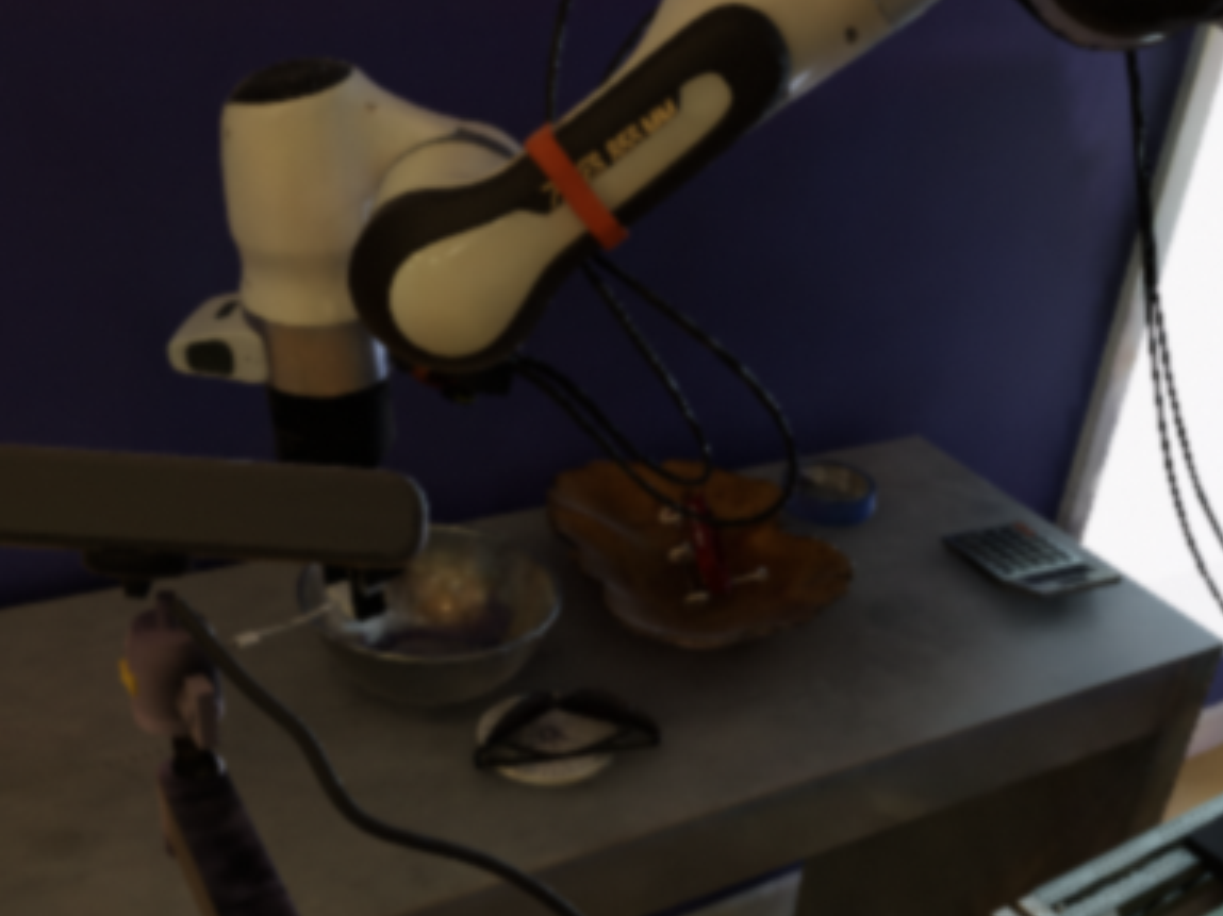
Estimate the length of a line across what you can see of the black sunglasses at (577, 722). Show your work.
Actual size: about 11.2 cm
Edges: (489, 735), (641, 714)
Apparent size = sqrt((641 - 489)^2 + (735 - 714)^2) = 153 px
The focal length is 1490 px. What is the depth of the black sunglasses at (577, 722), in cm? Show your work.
Distance = focal length * actual size / apparent size = 1490 * 11.2 / 153 = 109.1 cm
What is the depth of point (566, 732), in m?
1.104
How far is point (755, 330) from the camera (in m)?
1.463
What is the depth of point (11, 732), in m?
1.045
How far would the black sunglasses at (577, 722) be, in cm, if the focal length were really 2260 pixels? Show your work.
Distance = focal length * actual size / apparent size = 2260 * 11.2 / 153 = 165.4 cm
